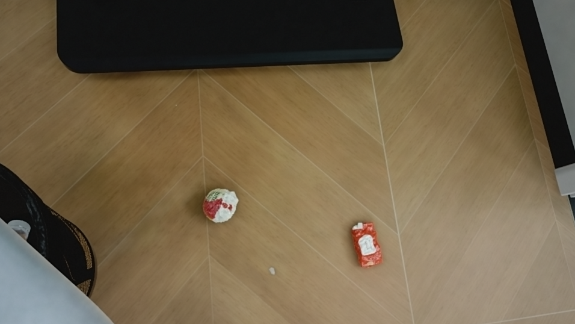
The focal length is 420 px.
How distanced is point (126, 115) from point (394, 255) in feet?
2.054

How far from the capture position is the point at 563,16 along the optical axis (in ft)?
3.217

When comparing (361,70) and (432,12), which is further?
(432,12)

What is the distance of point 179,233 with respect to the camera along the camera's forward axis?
2.675ft

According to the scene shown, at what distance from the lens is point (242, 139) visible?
88.8 centimetres

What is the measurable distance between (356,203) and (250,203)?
0.747 feet

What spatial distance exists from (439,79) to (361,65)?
201mm

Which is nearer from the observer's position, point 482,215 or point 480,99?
point 482,215

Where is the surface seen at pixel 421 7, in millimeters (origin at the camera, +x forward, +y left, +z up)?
(1066, -341, 394)

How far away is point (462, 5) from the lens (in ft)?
3.589

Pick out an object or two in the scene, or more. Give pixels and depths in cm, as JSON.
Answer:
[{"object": "red snack wrapper", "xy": [371, 254], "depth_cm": 84.9}]

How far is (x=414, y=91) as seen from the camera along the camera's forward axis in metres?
0.999

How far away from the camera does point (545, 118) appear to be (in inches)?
40.77

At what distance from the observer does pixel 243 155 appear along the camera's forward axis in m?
0.879

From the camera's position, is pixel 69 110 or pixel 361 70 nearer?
pixel 69 110

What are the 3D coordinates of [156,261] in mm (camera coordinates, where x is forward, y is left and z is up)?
(795, 249, -187)

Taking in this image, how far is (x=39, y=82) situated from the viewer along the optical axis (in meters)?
0.838

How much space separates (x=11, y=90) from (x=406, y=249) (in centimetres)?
86.3
